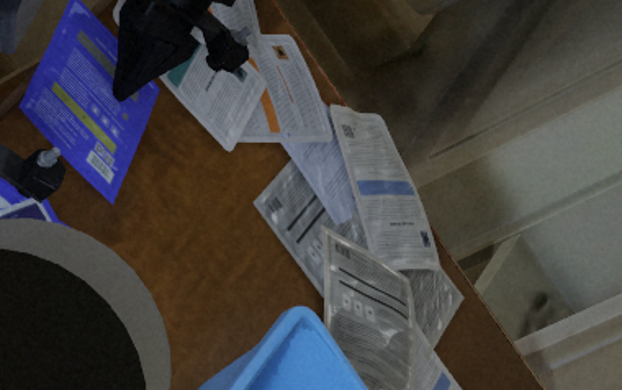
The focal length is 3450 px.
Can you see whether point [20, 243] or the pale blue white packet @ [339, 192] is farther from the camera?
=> the pale blue white packet @ [339, 192]
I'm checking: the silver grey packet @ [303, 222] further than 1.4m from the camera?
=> yes
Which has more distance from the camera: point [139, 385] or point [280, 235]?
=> point [280, 235]
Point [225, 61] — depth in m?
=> 2.94m
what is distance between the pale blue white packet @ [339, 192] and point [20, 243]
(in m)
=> 1.59m
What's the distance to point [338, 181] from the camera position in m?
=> 3.25m
